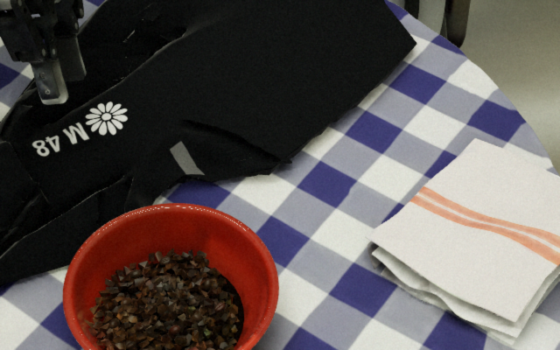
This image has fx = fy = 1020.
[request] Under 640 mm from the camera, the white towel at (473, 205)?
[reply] No.
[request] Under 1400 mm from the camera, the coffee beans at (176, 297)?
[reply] Yes.
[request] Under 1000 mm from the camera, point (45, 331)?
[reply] Yes.
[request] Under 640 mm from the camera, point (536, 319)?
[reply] No.
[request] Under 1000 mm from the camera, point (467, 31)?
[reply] No.
